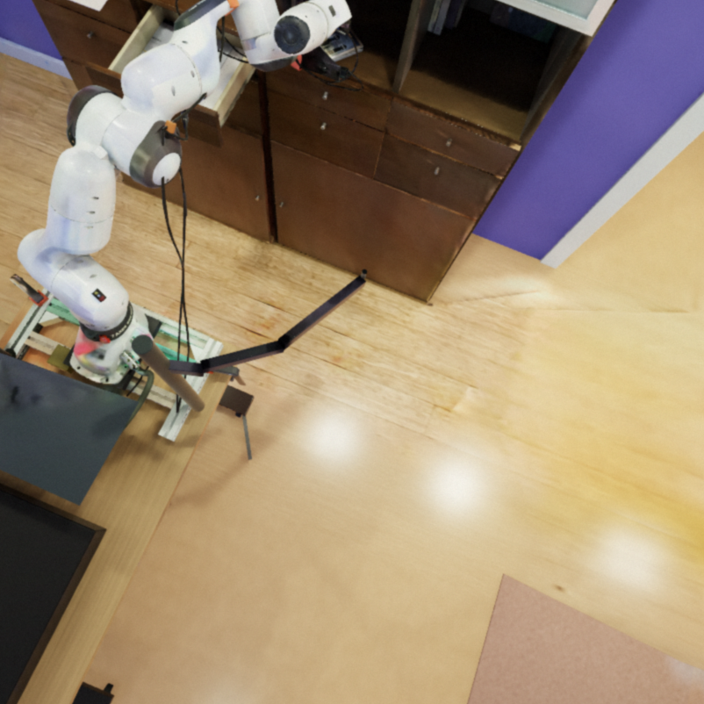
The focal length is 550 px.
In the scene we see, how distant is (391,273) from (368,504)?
924mm

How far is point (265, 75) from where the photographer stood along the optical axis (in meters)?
1.503

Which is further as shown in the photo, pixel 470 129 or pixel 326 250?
pixel 326 250

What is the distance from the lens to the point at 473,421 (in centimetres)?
229.6

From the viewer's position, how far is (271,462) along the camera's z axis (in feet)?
7.133

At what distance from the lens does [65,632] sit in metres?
1.340

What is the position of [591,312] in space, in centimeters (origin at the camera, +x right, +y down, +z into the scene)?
(107.5, -17.6, 248.6)

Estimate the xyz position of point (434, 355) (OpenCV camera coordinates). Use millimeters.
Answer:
(354, 16, 2359)

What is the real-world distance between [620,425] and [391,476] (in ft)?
3.294

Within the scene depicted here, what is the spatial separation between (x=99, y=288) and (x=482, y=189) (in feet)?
3.457

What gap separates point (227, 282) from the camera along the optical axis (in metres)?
2.362

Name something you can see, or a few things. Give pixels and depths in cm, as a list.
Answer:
- drawer (456, 143): 145.1 cm

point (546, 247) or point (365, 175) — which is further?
point (546, 247)

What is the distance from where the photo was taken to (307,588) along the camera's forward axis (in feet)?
6.766

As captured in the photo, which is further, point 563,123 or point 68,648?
point 563,123

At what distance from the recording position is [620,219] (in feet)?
8.654

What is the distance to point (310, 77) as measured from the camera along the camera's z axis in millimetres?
1421

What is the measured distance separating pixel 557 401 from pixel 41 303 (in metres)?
1.946
